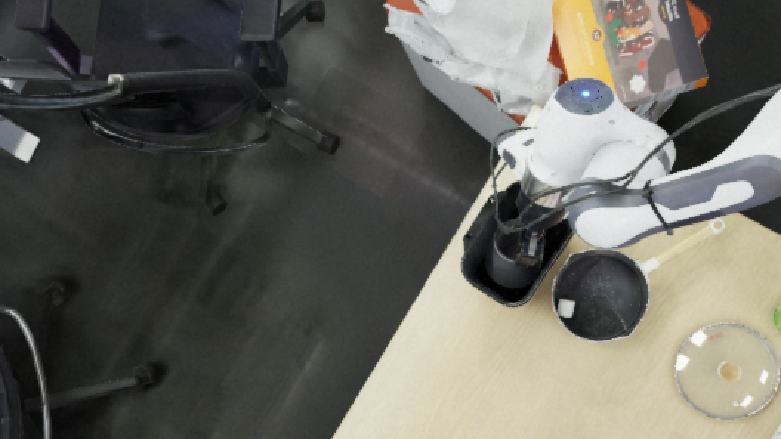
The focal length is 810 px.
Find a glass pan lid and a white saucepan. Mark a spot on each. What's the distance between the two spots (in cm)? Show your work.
Glass pan lid: at (732, 382), depth ~ 135.4 cm
White saucepan: at (617, 308), depth ~ 145.0 cm
Difference in the image plane ~ 20.7 cm
Depth difference = 145.0 - 135.4 = 9.6 cm
Total distance = sqrt(difference in the image plane**2 + depth difference**2) = sqrt(20.7**2 + 9.6**2) = 22.8 cm
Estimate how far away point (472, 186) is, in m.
2.268
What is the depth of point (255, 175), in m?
2.413
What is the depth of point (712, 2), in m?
2.144
